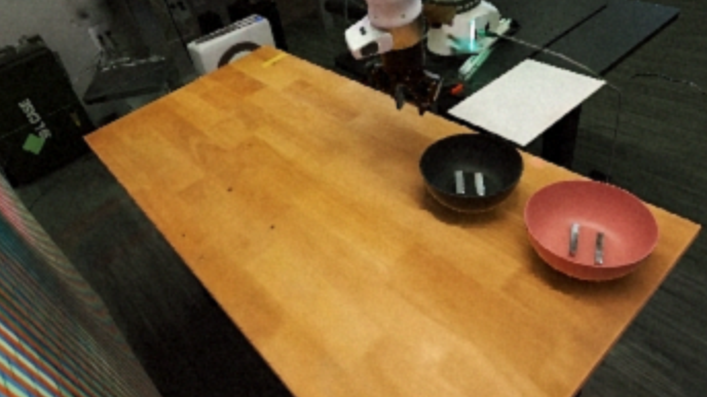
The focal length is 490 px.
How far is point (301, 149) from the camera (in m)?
1.073
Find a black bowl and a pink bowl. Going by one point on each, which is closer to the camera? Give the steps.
Black bowl: at (434, 165), depth: about 90.6 cm
Pink bowl: at (541, 221), depth: about 77.1 cm
Compare the depths: 77.1 < 90.6
Closer: pink bowl
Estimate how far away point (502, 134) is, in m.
1.021
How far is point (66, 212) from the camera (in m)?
2.280
